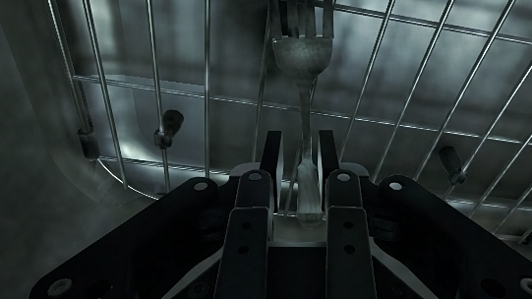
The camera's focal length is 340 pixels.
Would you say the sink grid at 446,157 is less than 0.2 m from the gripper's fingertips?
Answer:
Yes.
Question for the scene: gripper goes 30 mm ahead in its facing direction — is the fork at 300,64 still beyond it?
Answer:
No.
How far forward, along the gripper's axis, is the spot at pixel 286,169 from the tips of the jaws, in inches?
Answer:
2.5
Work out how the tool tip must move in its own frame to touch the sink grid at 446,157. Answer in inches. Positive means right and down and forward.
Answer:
[3.9, 1.4, 2.0]
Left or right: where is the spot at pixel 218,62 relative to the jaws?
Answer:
left
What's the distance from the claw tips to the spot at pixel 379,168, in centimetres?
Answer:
7.0
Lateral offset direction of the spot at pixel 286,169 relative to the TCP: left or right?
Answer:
left
